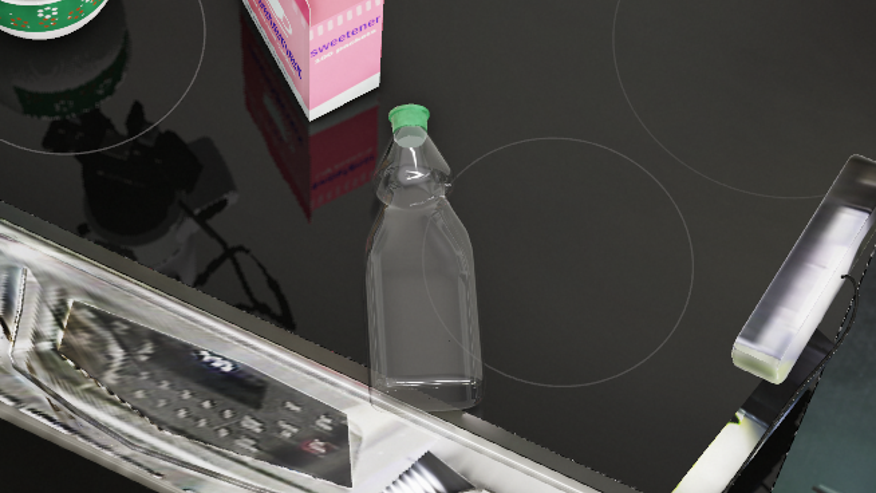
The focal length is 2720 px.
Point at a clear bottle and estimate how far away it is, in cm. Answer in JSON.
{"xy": [410, 311], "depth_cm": 192.0}
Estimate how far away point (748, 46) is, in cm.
210.9
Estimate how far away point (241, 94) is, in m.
2.06
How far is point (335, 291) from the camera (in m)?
1.99
